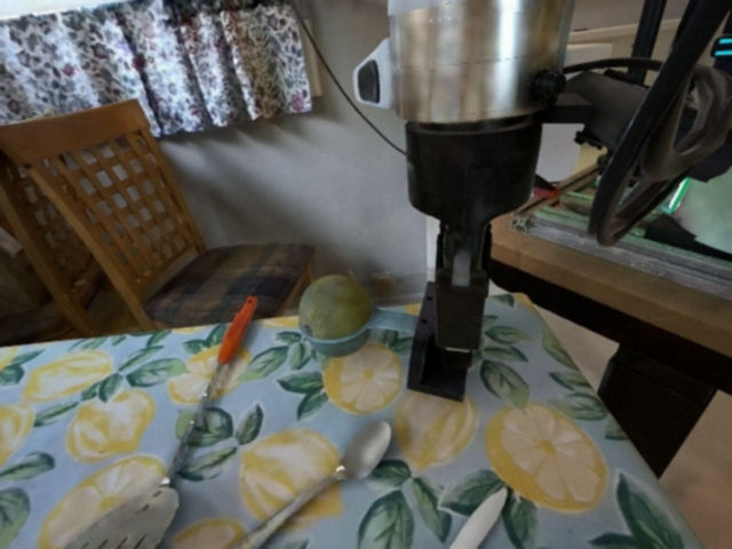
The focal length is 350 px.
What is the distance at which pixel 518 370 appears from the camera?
0.310 m

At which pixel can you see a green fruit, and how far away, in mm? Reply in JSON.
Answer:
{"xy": [326, 305], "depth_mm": 289}

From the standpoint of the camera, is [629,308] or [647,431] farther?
[647,431]

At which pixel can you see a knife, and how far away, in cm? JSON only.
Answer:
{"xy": [491, 510], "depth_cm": 21.8}

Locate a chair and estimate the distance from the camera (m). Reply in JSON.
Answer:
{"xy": [220, 294], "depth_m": 1.004}

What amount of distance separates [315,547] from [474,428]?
0.445ft

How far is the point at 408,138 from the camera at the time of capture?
199 millimetres

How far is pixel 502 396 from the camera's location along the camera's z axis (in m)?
0.289

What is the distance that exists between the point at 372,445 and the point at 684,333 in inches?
14.89

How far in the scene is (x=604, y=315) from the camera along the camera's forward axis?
0.459 metres

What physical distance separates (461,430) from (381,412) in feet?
0.211

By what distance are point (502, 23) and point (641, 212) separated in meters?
0.112

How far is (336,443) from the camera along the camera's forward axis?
0.271 metres

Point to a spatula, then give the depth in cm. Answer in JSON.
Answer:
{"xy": [159, 509], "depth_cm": 23.1}

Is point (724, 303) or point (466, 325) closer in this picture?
point (466, 325)

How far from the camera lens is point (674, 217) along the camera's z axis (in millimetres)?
443

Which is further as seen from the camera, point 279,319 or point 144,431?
point 279,319

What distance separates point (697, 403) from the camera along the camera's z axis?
42.4 cm

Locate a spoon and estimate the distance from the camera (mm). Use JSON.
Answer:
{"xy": [364, 442], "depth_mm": 260}

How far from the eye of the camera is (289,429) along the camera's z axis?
0.285m

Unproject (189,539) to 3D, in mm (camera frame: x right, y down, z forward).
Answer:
(-115, 172, 227)

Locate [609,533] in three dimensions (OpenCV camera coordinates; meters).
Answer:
(0.142, 0.152, 0.205)
